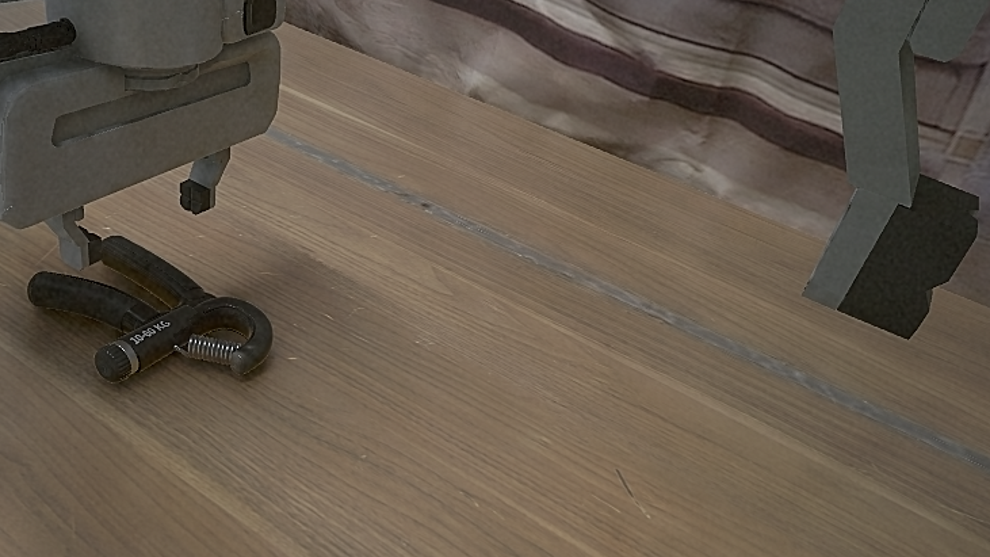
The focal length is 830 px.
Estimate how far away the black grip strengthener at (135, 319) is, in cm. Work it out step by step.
Physical size ≈ 14.6 cm
Endpoints: (43, 271), (242, 375)
Apparent size = sqrt((242 - 43)^2 + (375 - 271)^2) = 225 px
Distance = focal length * physical size / apparent size = 830 * 14.6 / 225 = 53.9 cm
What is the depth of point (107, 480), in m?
0.429
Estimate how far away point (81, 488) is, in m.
0.422
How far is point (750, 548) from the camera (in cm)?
46.9
